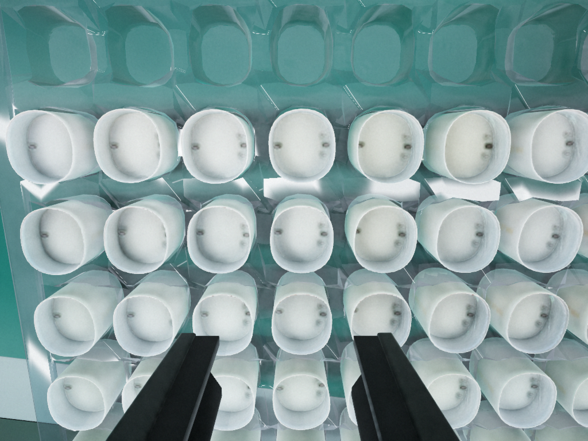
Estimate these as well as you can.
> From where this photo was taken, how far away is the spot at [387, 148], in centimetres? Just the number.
17.9
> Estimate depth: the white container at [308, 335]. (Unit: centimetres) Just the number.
19.9
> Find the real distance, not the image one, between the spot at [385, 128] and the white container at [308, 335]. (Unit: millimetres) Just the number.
103
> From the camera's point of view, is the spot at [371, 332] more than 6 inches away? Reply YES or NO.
YES.
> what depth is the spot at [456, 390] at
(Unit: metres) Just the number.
0.206
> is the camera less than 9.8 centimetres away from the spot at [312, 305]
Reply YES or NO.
NO.
